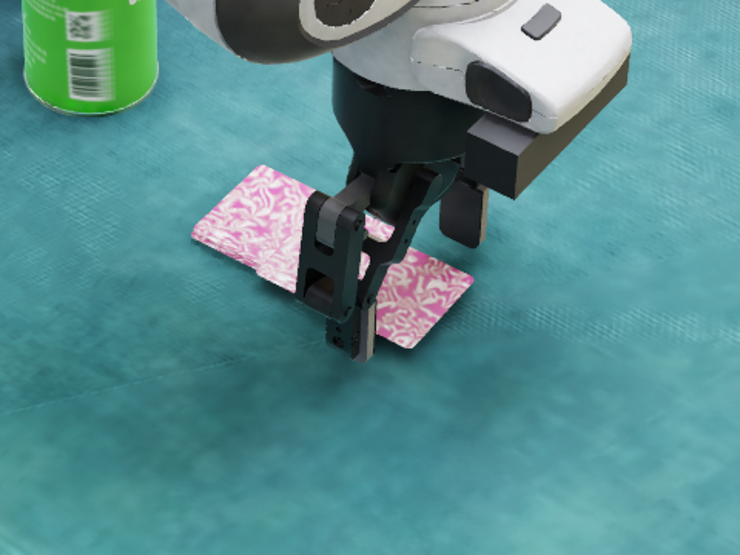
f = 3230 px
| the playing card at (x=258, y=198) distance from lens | 1.5 metres |
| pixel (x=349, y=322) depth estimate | 1.4 metres |
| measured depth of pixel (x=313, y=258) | 1.4 metres |
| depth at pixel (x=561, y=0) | 1.3 metres |
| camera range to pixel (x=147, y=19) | 1.6 metres |
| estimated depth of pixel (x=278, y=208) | 1.5 metres |
